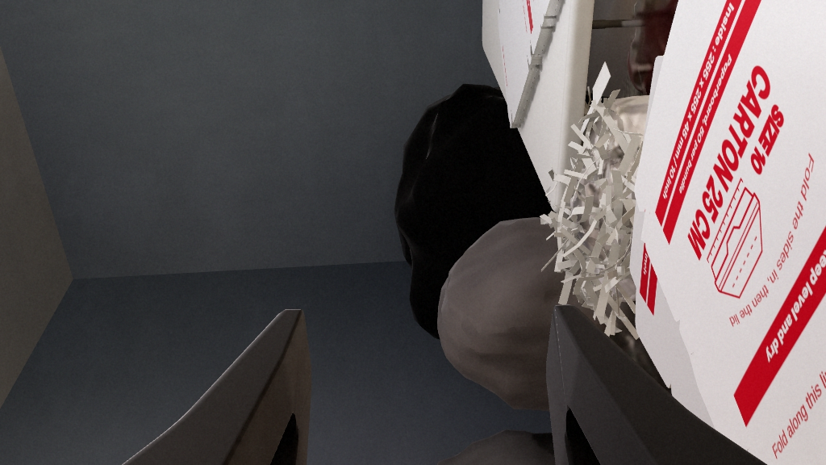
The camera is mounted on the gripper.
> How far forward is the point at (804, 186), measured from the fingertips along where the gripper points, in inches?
12.9 inches
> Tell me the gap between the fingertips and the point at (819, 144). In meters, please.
0.436 meters
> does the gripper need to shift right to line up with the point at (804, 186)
Yes
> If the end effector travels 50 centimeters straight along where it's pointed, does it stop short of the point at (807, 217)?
No
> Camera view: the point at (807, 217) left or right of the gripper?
Right
